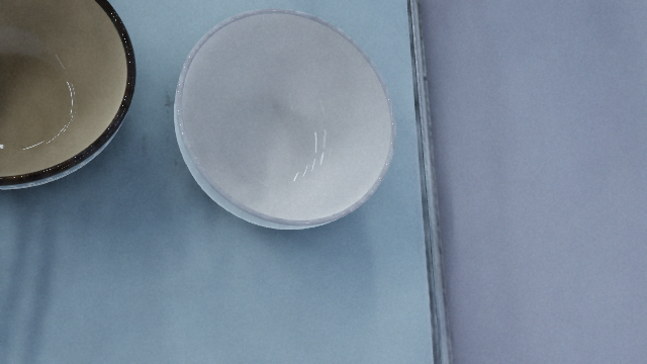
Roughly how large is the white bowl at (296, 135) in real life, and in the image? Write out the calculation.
Real size: about 12.0 cm
Edges: (173, 118), (395, 118)
Size in the image = 395 - 173 = 222 px
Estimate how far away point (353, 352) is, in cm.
31.6
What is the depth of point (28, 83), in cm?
27.7
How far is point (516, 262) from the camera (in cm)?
33.7
